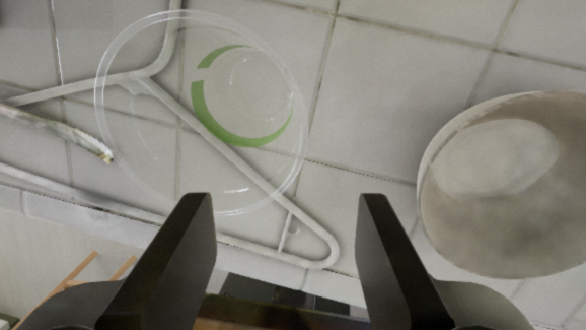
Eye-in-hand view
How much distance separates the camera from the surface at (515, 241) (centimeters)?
21.5 cm.

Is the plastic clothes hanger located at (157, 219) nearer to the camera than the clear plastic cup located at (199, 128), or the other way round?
The clear plastic cup.

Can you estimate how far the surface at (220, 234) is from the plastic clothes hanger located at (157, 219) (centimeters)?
6.4 cm.

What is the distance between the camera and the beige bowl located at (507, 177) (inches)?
9.0 in.

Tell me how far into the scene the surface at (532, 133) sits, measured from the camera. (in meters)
0.207 m.

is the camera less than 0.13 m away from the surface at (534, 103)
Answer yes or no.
No.

